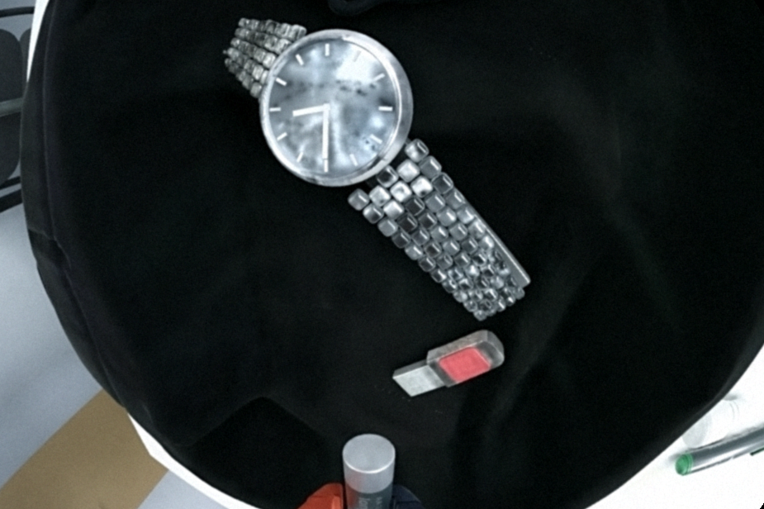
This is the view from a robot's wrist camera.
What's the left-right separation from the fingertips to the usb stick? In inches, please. 1.7 inches right
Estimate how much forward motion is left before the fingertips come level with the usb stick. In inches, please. 0.5 inches
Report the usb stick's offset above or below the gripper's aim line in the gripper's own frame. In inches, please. 1.7 inches up
